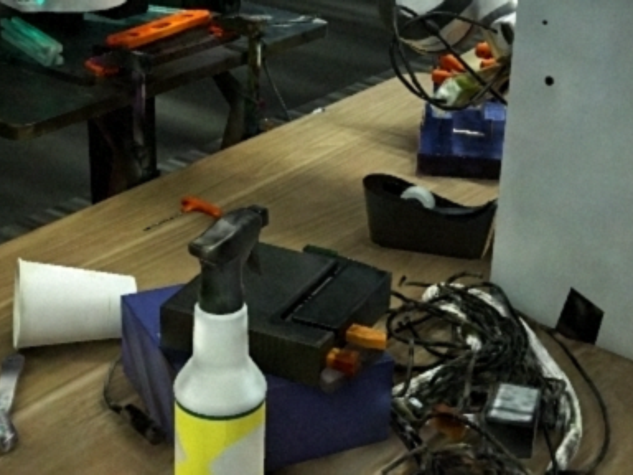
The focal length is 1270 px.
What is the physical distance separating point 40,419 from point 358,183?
62.1 cm

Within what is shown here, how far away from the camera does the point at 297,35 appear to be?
184.4 cm

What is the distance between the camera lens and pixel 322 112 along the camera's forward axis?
6.065 feet

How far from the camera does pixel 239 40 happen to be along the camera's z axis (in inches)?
71.11

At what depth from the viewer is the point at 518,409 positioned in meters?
1.09

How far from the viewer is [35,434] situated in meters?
1.09

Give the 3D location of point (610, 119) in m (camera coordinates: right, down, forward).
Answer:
(0.270, -0.108, 1.165)

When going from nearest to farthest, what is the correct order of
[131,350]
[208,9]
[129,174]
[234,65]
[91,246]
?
[131,350], [91,246], [129,174], [234,65], [208,9]

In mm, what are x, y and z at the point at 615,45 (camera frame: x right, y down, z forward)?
(268, -172, 1138)

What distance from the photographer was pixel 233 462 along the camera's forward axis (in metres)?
0.94

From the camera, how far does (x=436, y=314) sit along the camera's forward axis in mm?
1249

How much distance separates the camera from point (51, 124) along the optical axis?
1.50 metres

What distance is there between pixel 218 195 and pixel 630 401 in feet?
2.00

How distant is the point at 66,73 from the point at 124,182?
15.5 centimetres

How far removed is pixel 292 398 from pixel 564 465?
23.3cm

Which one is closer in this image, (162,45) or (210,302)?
(210,302)

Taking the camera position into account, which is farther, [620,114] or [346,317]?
[620,114]
